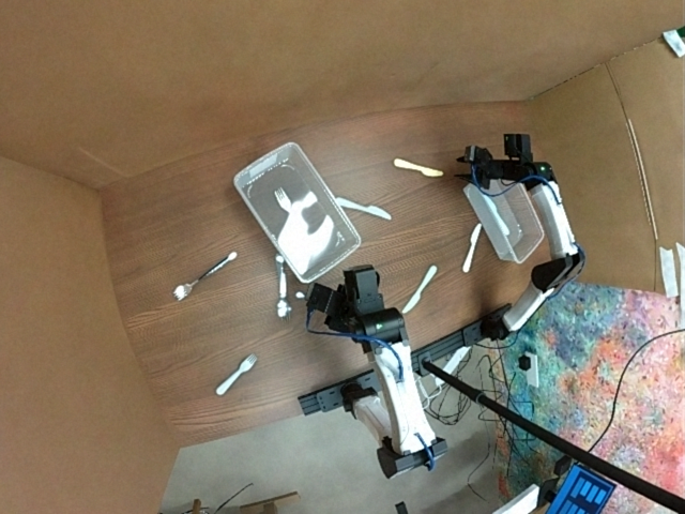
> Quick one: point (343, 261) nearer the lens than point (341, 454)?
Yes.
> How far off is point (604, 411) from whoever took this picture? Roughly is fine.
Approximately 101 cm.
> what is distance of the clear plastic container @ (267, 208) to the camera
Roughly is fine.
Approximately 81 cm.
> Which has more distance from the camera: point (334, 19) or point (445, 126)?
Point (445, 126).
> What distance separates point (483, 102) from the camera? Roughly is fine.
Approximately 100 cm.
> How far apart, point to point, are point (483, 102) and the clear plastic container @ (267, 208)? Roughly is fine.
Approximately 88 cm.
